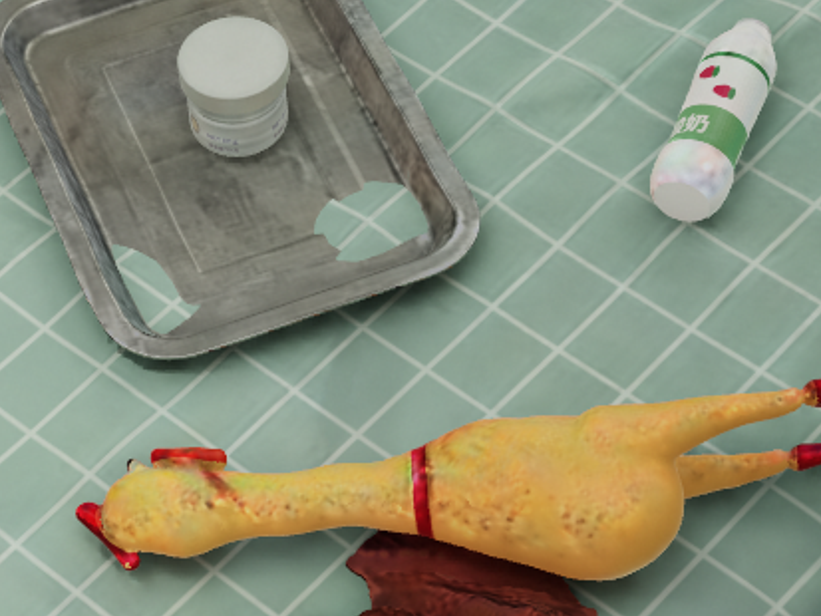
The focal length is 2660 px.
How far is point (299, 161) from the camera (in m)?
1.290
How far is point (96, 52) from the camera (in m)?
1.345
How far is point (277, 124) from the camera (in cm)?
128.4
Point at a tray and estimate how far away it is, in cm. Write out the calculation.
Location: (114, 62)
Opposite edges: (47, 209), (395, 60)
Apparent size = sqrt((395 - 47)**2 + (209 - 60)**2) = 379 px
True size ~ 18.7 cm
Distance from the camera = focal length * true size / apparent size = 2660 * 18.7 / 379 = 131.2 cm
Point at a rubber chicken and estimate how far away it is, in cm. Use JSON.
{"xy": [537, 483], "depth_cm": 109.4}
